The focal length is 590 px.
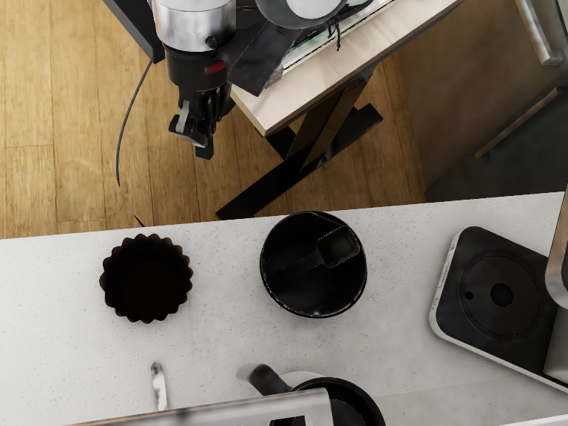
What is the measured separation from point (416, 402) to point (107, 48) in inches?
61.11

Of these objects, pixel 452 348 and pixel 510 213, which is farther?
pixel 510 213

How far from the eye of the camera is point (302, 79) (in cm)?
109.4

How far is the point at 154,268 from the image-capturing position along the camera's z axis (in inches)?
32.63

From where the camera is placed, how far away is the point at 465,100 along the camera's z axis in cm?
155.3

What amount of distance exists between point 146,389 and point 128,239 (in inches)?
7.79

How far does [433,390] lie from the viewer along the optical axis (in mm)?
841

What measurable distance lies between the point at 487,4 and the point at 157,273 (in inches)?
41.68

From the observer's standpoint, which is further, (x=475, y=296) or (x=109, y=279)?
(x=475, y=296)

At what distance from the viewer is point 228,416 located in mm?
273

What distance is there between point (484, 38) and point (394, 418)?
996 millimetres

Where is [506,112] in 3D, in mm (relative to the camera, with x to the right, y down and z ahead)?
(515, -233, 1372)

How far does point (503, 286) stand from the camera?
0.872 meters

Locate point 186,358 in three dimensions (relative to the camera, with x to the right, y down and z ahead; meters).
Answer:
(-0.131, 0.196, 0.801)

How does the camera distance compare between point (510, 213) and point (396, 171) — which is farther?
point (396, 171)

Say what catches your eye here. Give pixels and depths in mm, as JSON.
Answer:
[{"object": "dark brown fluted cup", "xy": [163, 274], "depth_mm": 829}, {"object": "black scoop", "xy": [342, 248], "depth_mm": 794}, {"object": "metal spoon", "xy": [161, 398], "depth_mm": 774}]

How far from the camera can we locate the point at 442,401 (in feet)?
2.753

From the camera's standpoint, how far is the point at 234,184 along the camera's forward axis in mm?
1857
